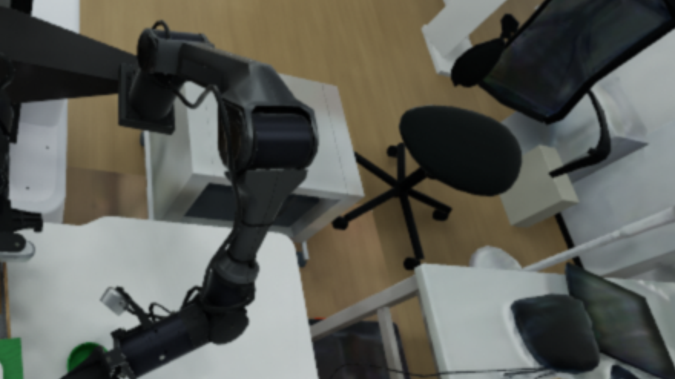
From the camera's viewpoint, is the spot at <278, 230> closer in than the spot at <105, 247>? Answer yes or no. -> No.
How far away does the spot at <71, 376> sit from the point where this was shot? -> 55 centimeters.
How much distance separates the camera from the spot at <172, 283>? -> 86 centimeters.
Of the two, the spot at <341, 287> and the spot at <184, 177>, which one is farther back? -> The spot at <341, 287>.
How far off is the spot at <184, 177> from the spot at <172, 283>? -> 64 centimeters.
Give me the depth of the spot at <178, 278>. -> 87 centimeters.
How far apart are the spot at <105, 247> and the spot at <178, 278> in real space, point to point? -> 14 centimeters.
